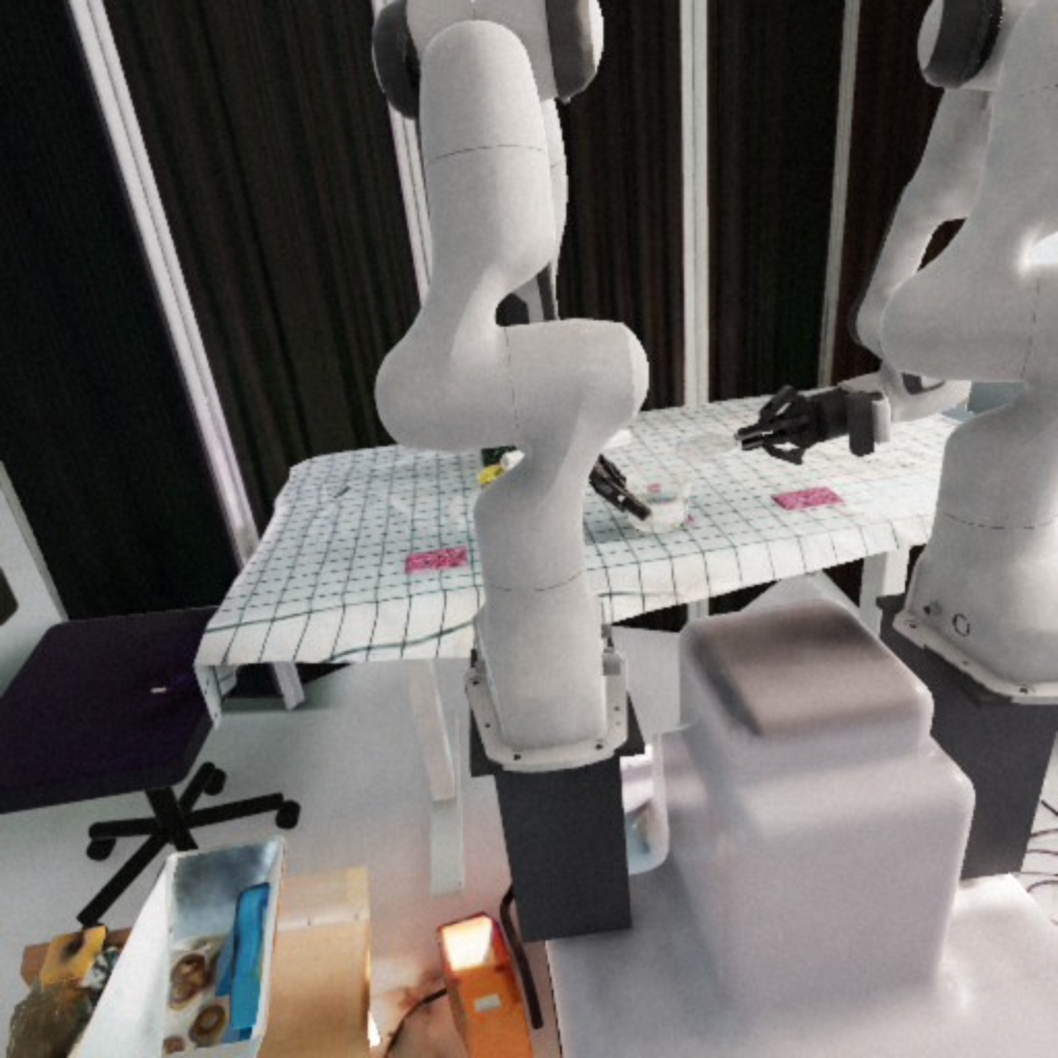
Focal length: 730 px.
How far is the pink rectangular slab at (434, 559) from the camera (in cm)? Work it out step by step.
Real span ≈ 9.5 cm
Edges: (405, 564), (466, 555)
Apparent span = sqrt((466 - 405)^2 + (564 - 555)^2) = 62 px
Distance from the camera = focal length * real span / apparent span = 730 * 9.5 / 62 = 111.9 cm
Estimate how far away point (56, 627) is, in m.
1.59
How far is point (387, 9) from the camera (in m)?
0.67
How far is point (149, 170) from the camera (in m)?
1.49
